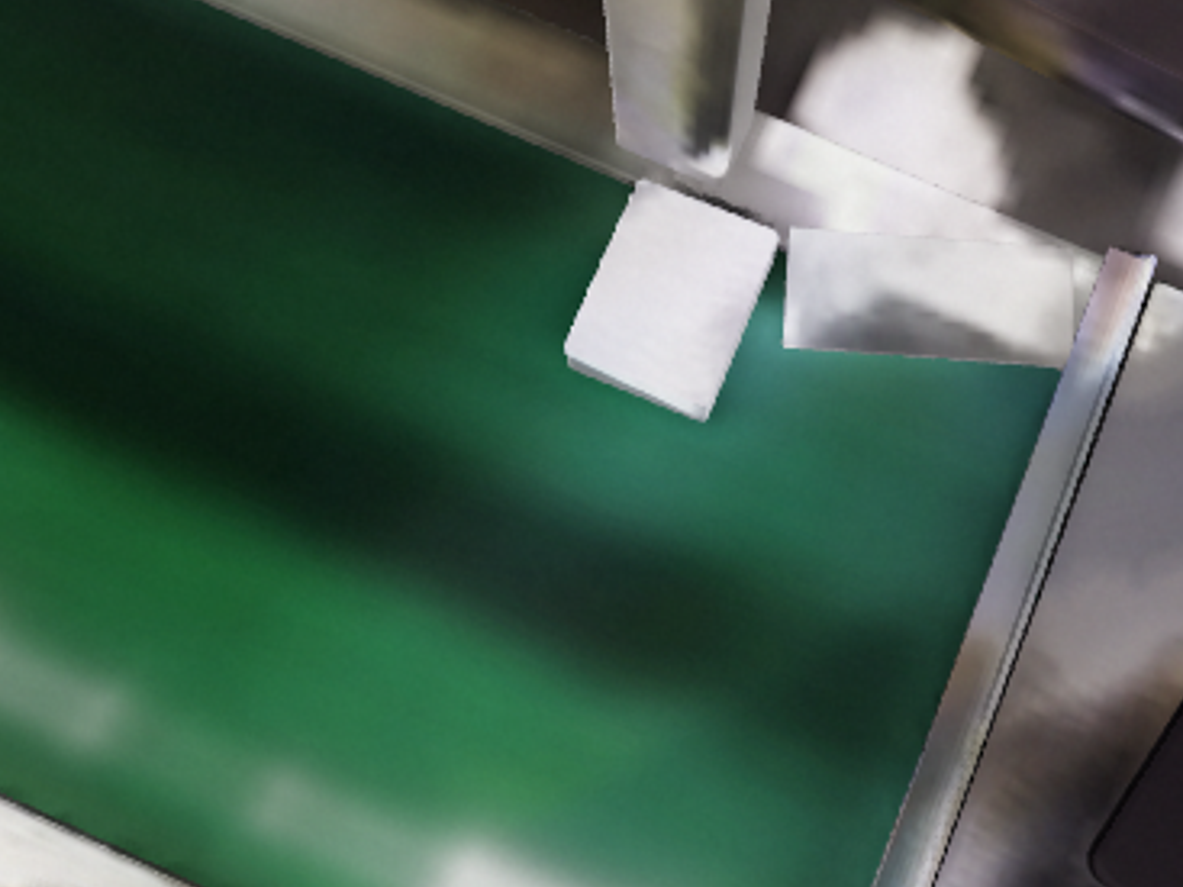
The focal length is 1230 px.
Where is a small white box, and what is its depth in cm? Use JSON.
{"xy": [623, 333], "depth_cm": 58.6}
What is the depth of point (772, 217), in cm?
62.9
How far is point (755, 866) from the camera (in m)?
0.57
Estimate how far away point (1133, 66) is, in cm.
60.8
